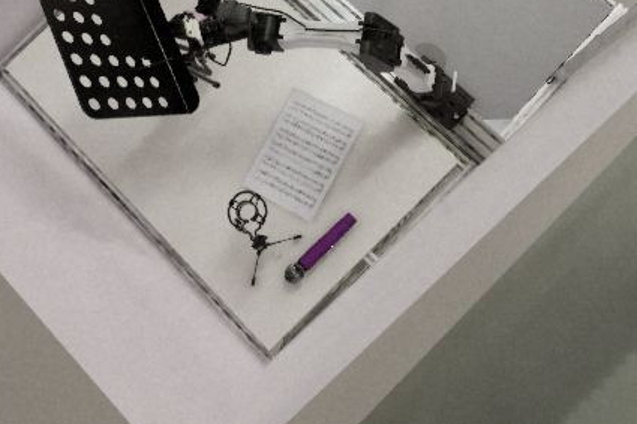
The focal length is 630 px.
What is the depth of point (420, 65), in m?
1.428
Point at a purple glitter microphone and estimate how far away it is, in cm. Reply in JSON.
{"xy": [315, 250], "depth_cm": 163.4}
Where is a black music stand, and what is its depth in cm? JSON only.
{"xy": [141, 30], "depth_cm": 125.0}
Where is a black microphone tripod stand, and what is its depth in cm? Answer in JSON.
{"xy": [261, 244], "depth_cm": 150.1}
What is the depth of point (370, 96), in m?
1.721
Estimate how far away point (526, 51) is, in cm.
169.4
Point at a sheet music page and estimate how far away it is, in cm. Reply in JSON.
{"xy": [303, 159], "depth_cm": 171.0}
